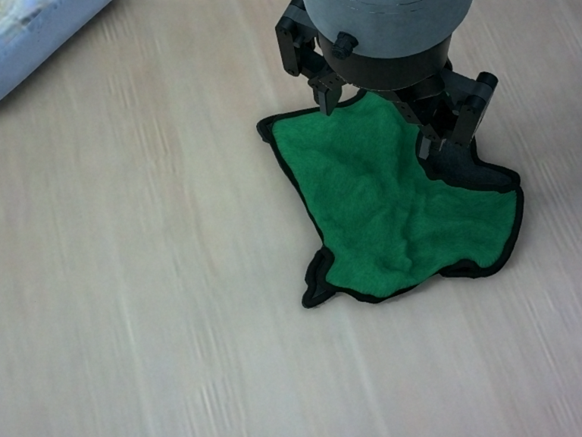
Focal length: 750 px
distance camera pixel (314,434)
A) 60 cm
B) 31 cm
C) 114 cm
Answer:
A
Where along the depth axis is pixel (560,259), counting from the camera?
A) 6 cm
B) 29 cm
C) 62 cm
D) 14 cm
Answer:
C
What is the depth value of pixel (169,190)?
A) 34 cm
B) 8 cm
C) 17 cm
D) 68 cm
Answer:
D
How far away from the viewer does pixel (113,269) sit?
A) 66 cm
B) 41 cm
Answer:
A
Depth estimate for pixel (6,297), please.
A) 66 cm
B) 32 cm
C) 135 cm
Answer:
A
Pixel (76,171) — depth?
A) 137 cm
B) 69 cm
C) 49 cm
D) 97 cm
Answer:
B
Compute the depth of pixel (195,94) in camera coordinates.
A) 21 cm
B) 32 cm
C) 71 cm
D) 47 cm
Answer:
C
